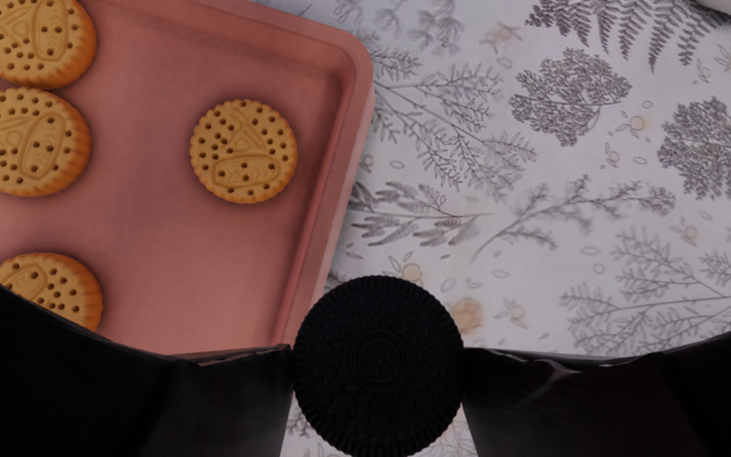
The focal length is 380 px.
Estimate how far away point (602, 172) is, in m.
0.226
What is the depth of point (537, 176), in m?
0.222
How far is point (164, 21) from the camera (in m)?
0.189
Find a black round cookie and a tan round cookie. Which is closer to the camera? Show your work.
Black round cookie: at (346, 377), depth ≈ 9.8 cm
Tan round cookie: at (232, 148), depth ≈ 17.7 cm
Compare the depths: 9.8 < 17.7
Closer: black round cookie
